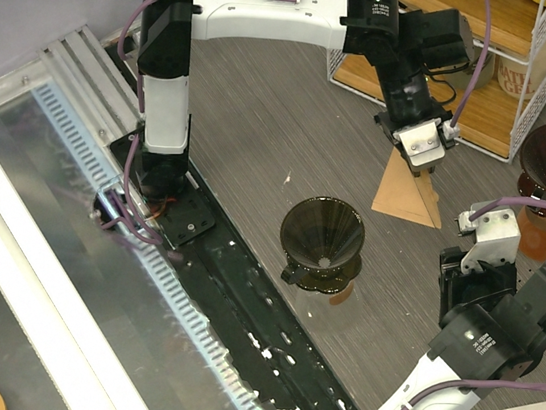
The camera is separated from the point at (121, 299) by 1.97 m.
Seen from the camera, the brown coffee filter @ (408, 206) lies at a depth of 1.87 m.
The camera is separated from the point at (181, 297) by 1.97 m.
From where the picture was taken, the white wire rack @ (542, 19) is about 1.77 m away.
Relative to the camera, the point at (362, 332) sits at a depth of 1.93 m.
